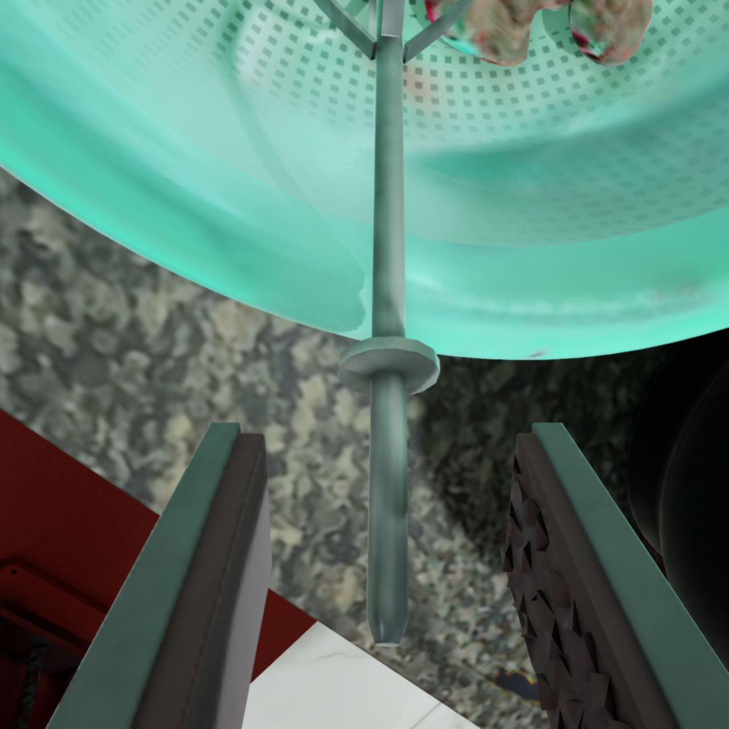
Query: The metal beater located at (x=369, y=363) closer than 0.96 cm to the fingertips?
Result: no
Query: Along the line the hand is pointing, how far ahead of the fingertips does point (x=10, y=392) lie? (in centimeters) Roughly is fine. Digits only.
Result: 12
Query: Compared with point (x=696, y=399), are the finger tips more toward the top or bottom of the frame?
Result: bottom
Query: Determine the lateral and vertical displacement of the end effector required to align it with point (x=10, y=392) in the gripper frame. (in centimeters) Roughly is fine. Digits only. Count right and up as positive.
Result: (-11, -4)
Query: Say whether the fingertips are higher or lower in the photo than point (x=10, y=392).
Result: lower
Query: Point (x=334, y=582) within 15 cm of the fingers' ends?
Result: no
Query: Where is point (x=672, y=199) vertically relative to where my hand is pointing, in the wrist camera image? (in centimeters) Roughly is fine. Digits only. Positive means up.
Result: 2
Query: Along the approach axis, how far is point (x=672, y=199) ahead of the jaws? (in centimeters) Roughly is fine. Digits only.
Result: 9
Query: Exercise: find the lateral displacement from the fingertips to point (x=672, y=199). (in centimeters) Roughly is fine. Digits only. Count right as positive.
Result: 7
